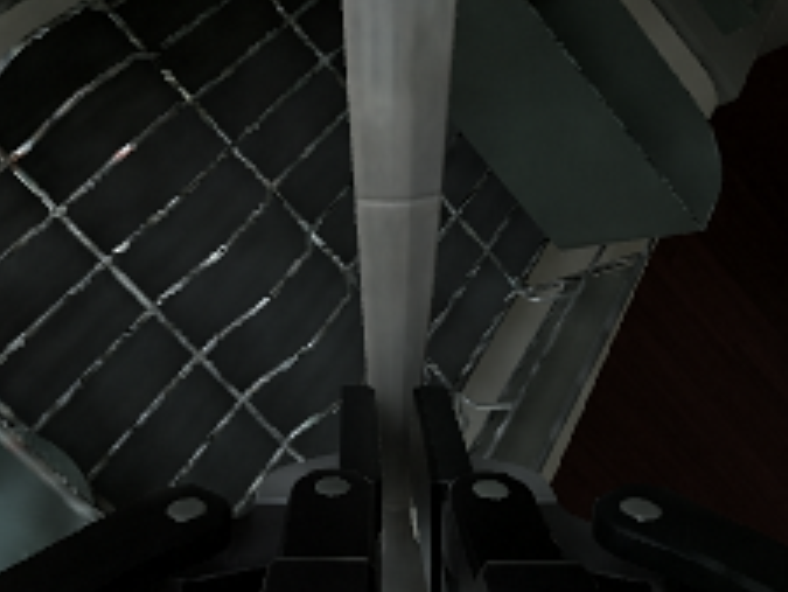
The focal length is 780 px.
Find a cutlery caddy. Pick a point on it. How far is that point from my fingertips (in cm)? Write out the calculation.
Where the fingertips would meet: at (394, 435), depth ≈ 15.3 cm
Cutlery caddy: at (558, 110), depth ≈ 42.6 cm
Ahead = object depth - fingertip depth = 42.6 - 15.3 = 27.3 cm
Right of the fingertips ≈ 10.4 cm
Down from the fingertips ≈ -9.5 cm
Total distance = √(ahead² + right² + down²) = √(27.3² + 10.4² + (-9.5)²) = 30.7 cm
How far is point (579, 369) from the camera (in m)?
0.408
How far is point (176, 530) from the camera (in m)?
0.096
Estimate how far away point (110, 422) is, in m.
0.360
